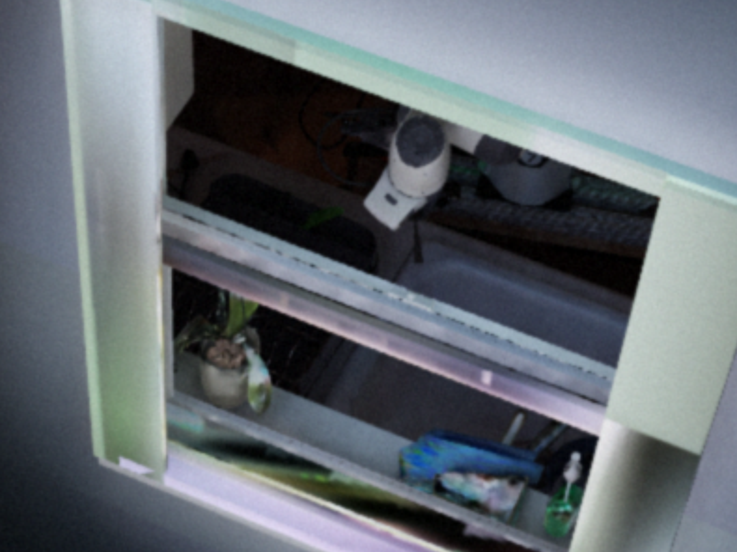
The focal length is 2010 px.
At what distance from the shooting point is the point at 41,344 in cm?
275.6

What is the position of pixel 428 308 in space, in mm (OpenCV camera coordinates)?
(72, 39, 2423)

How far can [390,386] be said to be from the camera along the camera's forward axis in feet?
11.105

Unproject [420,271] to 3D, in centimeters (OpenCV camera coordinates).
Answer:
(8.8, -0.8, 338.4)

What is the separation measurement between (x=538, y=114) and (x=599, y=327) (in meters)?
1.363

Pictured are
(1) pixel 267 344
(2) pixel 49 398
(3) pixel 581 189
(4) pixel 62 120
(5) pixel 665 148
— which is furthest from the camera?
(3) pixel 581 189

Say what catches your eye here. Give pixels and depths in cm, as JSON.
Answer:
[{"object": "blue cloth", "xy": [452, 455], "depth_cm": 284.6}, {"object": "potted plant", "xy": [230, 355], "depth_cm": 282.5}, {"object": "small soap bottle", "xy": [571, 480], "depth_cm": 269.6}]

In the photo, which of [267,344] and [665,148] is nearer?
[665,148]

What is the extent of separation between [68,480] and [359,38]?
1.173 m

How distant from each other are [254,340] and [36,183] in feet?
1.561

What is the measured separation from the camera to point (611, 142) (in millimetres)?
2009

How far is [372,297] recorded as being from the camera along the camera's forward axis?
242.9cm

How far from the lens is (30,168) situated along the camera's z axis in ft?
8.114

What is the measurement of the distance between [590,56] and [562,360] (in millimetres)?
546

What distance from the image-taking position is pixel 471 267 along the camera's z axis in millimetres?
3397

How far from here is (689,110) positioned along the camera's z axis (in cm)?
193.8

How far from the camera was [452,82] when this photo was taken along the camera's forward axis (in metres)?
2.050

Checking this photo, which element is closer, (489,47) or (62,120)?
(489,47)
